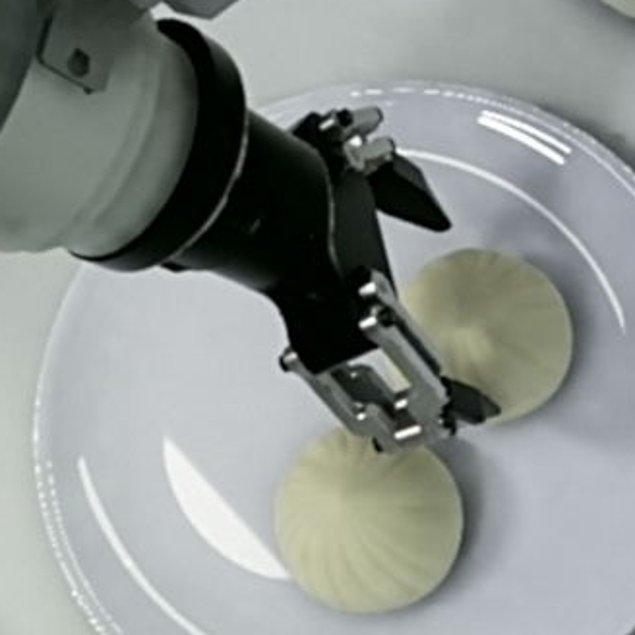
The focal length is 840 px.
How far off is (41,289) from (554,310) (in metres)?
0.289

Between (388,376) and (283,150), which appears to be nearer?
(283,150)

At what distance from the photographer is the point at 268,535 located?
38.0 cm

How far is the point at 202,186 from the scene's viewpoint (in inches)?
8.00

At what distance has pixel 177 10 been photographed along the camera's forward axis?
6.81 inches

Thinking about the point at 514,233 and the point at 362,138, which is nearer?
the point at 362,138

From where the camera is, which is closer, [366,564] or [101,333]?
[366,564]

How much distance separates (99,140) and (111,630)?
0.858ft

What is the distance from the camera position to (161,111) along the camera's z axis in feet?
0.641

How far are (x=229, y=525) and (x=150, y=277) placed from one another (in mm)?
143

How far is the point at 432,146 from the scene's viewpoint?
0.427 m

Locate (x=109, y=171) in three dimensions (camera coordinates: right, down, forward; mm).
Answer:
(-47, -33, 185)

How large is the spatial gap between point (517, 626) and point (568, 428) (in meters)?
0.084

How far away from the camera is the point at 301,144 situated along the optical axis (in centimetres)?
25.2

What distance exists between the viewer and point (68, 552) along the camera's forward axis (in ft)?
1.260

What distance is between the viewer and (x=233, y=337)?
0.425 meters

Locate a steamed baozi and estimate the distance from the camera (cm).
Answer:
[361, 552], 32.2 cm

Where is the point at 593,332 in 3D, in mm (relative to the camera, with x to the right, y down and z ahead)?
(117, 7, 374)
